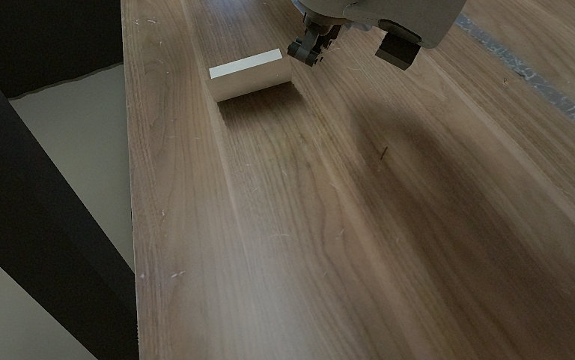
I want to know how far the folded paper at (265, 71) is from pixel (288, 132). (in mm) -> 78 mm
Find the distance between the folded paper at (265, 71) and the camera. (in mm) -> 599 mm
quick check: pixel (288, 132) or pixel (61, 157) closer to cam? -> pixel (288, 132)
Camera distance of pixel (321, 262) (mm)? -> 459 mm
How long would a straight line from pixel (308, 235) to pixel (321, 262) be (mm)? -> 35 mm
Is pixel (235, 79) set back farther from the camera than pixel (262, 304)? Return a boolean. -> true
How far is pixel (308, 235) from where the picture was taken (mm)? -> 483 mm
